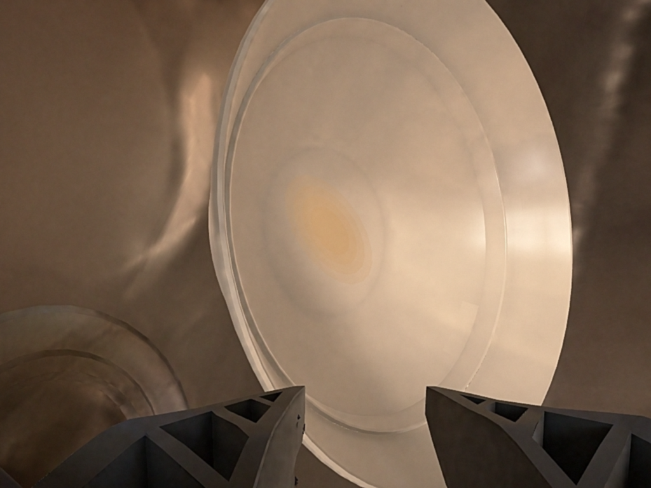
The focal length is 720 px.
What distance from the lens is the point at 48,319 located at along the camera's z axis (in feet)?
0.759

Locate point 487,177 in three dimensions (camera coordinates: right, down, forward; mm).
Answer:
(70, -28, 307)

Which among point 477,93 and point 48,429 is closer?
point 48,429

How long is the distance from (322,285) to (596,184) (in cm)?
26.6

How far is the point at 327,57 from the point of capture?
25.8 cm

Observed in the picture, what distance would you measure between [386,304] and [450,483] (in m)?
0.200

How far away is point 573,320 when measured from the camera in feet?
1.386

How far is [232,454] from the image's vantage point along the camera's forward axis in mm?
75

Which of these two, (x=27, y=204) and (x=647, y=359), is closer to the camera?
(x=27, y=204)

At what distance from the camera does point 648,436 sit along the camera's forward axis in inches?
2.71

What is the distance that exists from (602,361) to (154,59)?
11.26 inches

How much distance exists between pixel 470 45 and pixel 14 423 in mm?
213

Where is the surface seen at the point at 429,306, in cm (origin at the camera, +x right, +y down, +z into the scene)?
(4.3, 2.6, 29.9)

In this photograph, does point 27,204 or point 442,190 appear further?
point 442,190

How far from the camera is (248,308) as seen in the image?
20.7 centimetres

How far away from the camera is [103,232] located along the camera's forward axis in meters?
0.249

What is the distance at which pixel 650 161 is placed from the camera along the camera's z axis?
1.469 feet

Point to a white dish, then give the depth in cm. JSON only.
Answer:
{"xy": [494, 302], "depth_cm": 30.0}
